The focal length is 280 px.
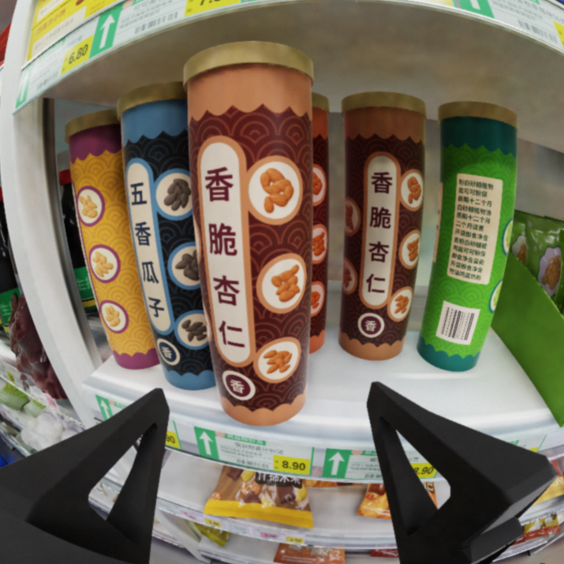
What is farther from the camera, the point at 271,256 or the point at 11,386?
the point at 11,386

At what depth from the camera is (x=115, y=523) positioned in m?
0.060

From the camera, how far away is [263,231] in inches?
5.02

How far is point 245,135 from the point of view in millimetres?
111

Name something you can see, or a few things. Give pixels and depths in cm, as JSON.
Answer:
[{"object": "green crisp can", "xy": [478, 262], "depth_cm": 17.7}, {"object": "snack can", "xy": [252, 251], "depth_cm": 13.0}]

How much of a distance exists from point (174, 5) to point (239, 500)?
43.3 centimetres

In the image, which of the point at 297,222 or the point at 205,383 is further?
the point at 205,383

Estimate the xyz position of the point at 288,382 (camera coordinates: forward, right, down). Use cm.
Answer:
(16.6, 0.4, 6.2)

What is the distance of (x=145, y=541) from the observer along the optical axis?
6.0 cm

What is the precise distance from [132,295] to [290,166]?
163mm

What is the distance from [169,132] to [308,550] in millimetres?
671

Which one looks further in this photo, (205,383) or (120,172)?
(205,383)

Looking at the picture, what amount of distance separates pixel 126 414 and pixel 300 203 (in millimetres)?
116

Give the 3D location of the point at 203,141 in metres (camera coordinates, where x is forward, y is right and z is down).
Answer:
(0.117, -0.036, -0.066)

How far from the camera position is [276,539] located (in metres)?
0.252

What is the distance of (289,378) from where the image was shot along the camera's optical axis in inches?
6.53

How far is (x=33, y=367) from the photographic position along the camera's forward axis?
194mm

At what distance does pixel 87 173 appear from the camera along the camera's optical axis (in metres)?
0.164
